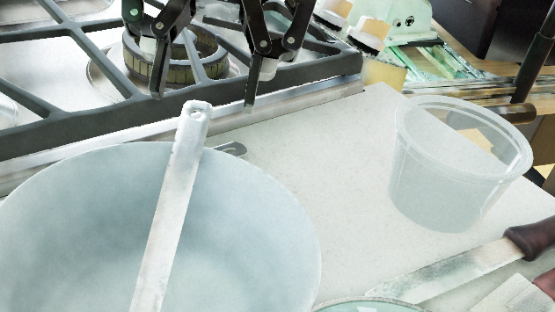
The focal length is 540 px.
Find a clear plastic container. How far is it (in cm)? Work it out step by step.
Position in the image: (442, 188)
Edges: (391, 158), (524, 173)
Size in pixels = √((524 − 391)² + (173 − 158)²) = 134 px
Actual size ≈ 10.2 cm
Depth = focal length × actual size ÷ size in pixels = 540 × 10.2 ÷ 134 = 41.1 cm
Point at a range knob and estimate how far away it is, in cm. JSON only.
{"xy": [369, 35], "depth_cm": 65.7}
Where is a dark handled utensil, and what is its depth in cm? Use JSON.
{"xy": [441, 277], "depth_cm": 39.5}
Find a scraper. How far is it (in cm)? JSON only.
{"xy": [521, 302], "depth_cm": 38.5}
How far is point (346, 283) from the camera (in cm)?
38.1
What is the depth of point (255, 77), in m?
0.36
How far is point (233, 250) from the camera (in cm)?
37.6
